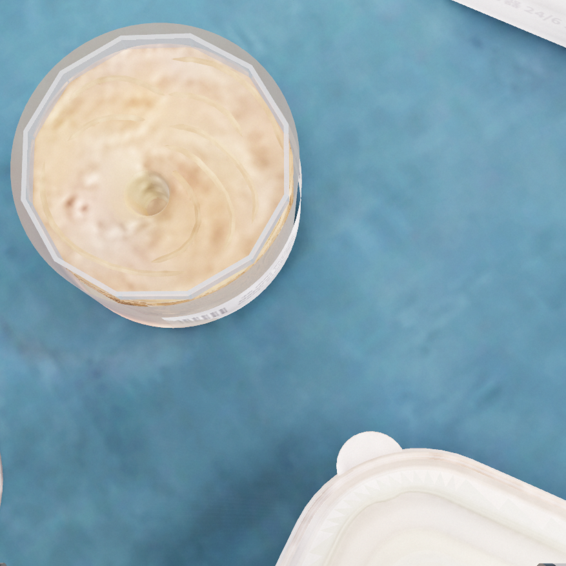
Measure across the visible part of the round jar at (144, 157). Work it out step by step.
True size ≈ 9.2 cm
Edges: (38, 84), (288, 256)
Apparent size = √((288 - 38)² + (256 - 84)²) = 303 px
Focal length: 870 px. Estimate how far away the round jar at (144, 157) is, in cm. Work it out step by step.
Depth = focal length × true size / apparent size = 870 × 9.2 / 303 = 26.4 cm
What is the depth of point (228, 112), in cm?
25.3
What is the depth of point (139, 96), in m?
0.257
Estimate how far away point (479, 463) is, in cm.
22.1
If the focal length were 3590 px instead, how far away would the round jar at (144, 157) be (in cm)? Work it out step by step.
Depth = focal length × true size / apparent size = 3590 × 9.2 / 303 = 109.0 cm
